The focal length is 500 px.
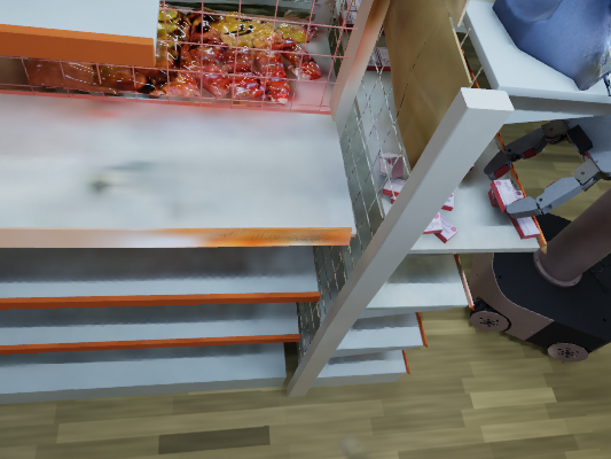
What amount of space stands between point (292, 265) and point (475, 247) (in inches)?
17.80

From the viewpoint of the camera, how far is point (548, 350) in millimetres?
1885

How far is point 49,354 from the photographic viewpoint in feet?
4.936

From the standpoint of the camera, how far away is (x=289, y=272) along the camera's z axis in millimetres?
1195

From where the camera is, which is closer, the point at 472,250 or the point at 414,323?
the point at 472,250

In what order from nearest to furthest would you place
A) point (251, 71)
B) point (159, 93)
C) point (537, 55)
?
point (537, 55) → point (159, 93) → point (251, 71)

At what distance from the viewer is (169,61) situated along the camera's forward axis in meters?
1.002

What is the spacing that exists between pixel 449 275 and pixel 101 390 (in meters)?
1.069

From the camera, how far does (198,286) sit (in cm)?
113.4

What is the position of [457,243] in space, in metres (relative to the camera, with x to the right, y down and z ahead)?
(0.283, 0.027, 0.919)

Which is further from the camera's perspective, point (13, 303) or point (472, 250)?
point (13, 303)

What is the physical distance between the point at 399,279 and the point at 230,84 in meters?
0.591

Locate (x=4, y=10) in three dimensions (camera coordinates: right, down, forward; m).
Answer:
(-0.329, -0.238, 0.553)

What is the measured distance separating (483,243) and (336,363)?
86.3cm

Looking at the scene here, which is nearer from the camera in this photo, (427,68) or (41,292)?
(427,68)

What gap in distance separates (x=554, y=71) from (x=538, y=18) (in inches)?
2.65

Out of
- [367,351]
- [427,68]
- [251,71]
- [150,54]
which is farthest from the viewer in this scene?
[367,351]

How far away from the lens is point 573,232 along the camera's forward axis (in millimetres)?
1672

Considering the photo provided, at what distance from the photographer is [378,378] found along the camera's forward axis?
1701 millimetres

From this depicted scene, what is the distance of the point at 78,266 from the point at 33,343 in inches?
12.33

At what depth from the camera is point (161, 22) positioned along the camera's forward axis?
1.080 meters

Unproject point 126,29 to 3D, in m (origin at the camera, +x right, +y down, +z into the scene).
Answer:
(-0.204, -0.228, 0.573)

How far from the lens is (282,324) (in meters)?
1.410
